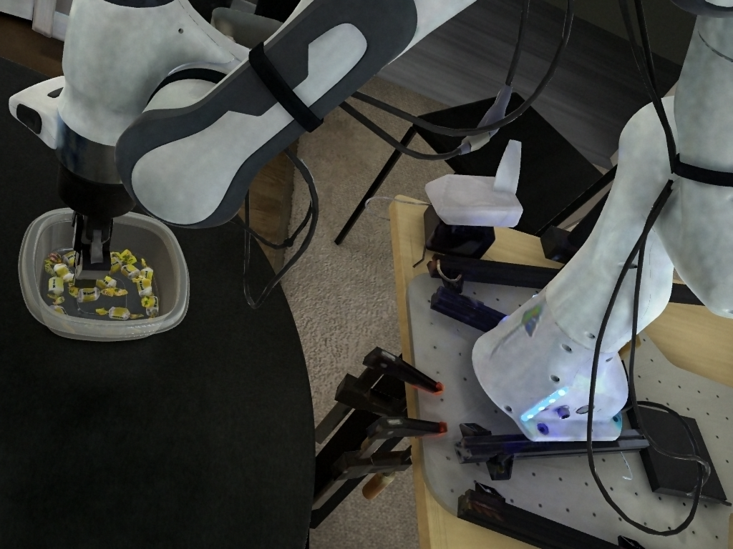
What's the depth to the yellow sweet seen at (93, 292)? Tell me briefly.
=> 801 millimeters.
What's the depth to the spot at (280, 1)? Tell me briefly.
=> 2326 millimeters.
What's the depth to the spot at (321, 189)? Tell me briefly.
=> 2316 millimeters.
